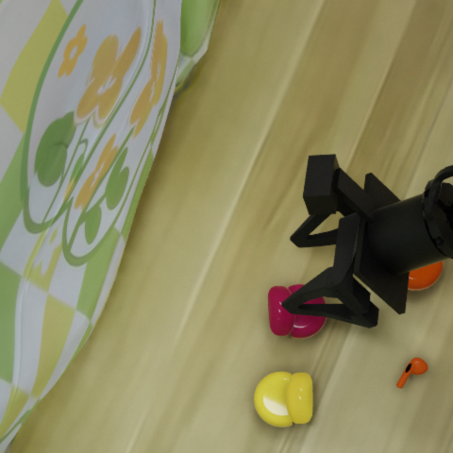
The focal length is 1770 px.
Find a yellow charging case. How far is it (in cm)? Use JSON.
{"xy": [273, 393], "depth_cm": 158.8}
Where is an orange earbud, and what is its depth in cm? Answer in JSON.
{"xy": [421, 368], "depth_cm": 159.1}
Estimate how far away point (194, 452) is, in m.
1.610
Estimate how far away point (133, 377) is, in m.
1.630
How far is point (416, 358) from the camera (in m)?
1.594
